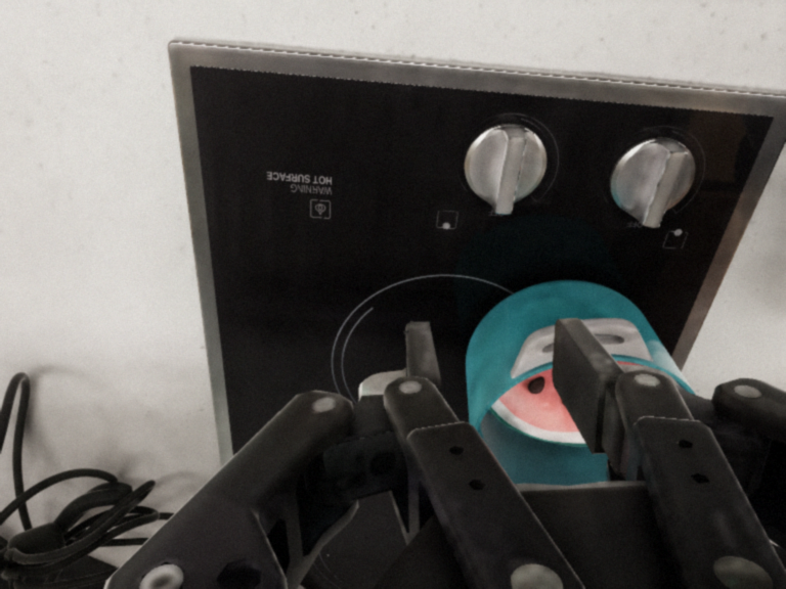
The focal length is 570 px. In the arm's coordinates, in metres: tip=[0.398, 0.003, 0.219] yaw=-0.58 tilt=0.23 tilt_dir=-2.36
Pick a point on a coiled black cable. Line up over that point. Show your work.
Coiled black cable: pixel (22, 547)
Going straight down, the gripper lands at: (458, 171)
Error right in the picture ≈ -0.295 m
Error up in the picture ≈ -0.247 m
Picture right, in the arm's axes = (cos(yaw), sin(yaw)) = (cos(-0.58), sin(-0.58)) = (0.836, -0.548)
Picture up, in the arm's axes = (-sin(yaw), cos(yaw)) = (0.548, 0.836)
Move = error right × picture right + error up × picture up = -0.295 × (0.836, -0.548) + (-0.247) × (0.548, 0.836) = (-0.382, -0.045) m
Target = tip + move = (0.398, 0.003) + (-0.382, -0.045) = (0.016, -0.042) m
Distance to move = √((-0.382)² + (-0.045)²) = 0.385 m
Already lined up (within 0.02 m)? 0.385 ≥ 0.02, so no
